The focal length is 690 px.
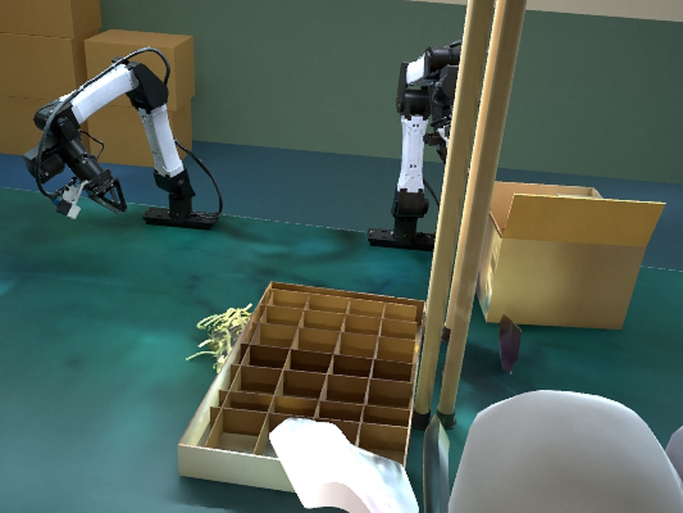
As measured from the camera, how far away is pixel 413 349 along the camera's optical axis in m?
1.380

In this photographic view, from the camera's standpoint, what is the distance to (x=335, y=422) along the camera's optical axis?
1147 millimetres

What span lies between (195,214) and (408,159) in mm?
602

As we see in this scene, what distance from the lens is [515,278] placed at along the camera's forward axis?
4.945ft

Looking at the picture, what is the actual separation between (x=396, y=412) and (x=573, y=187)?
2.933 feet

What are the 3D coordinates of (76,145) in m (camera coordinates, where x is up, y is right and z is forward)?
(0.250, -0.599, 1.551)

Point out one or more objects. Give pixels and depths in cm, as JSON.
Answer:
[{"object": "cardboard compartment grid", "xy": [324, 326], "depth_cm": 144.6}]

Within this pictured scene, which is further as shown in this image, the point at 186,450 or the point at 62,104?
the point at 62,104

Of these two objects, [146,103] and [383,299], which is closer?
[383,299]

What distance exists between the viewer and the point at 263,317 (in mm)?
1417

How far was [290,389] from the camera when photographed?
1.272 metres

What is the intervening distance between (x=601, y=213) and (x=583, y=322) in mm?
276

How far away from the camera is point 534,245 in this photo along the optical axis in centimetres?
147.0

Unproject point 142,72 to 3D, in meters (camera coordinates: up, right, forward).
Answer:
(0.429, -0.463, 1.603)

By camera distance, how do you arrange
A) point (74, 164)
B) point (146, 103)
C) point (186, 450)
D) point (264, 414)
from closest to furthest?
point (186, 450) → point (264, 414) → point (74, 164) → point (146, 103)

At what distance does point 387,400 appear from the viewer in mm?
1266

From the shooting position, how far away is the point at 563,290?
1521 millimetres

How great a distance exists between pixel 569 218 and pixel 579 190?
38.9 cm
